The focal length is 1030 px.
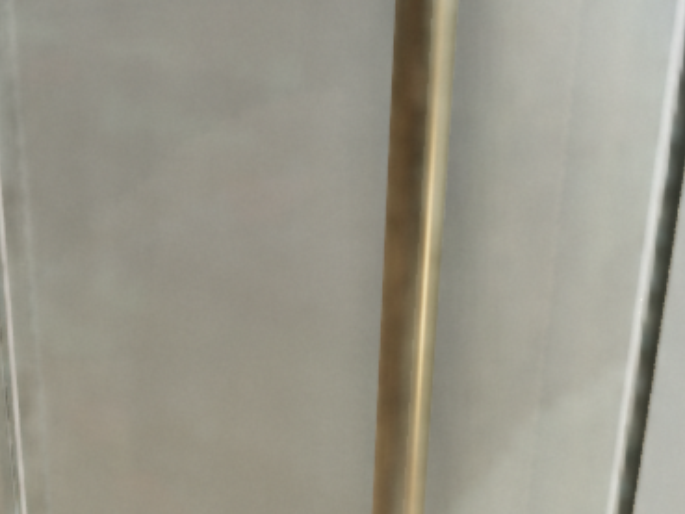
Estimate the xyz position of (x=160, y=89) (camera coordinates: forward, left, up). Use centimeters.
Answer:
(29.2, 5.0, 4.7)

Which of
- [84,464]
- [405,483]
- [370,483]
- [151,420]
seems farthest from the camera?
[84,464]

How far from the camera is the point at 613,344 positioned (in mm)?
219

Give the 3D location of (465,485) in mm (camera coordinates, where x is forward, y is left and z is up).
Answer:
(257, -31, -57)

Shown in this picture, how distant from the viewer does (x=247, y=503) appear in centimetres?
31.5

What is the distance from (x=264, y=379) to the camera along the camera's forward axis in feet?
0.97

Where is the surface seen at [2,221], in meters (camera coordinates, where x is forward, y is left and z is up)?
(0.353, 0.112, 0.012)

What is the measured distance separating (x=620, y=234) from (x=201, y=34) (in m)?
0.13

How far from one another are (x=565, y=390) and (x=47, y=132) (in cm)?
18.8

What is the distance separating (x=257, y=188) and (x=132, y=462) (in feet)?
0.40

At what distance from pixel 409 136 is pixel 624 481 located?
0.10 m

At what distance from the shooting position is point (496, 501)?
0.25 m

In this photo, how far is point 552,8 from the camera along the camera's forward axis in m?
0.21

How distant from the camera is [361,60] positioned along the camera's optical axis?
243mm

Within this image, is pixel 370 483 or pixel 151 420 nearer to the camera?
pixel 370 483

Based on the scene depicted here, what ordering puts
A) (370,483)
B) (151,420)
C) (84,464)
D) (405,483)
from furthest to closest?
1. (84,464)
2. (151,420)
3. (370,483)
4. (405,483)

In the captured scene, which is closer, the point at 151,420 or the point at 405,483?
the point at 405,483

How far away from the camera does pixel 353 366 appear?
0.890ft

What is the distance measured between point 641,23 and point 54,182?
0.21m

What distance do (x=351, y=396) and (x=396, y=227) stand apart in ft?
0.26

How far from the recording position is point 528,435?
0.787 feet

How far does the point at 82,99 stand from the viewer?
0.32 m
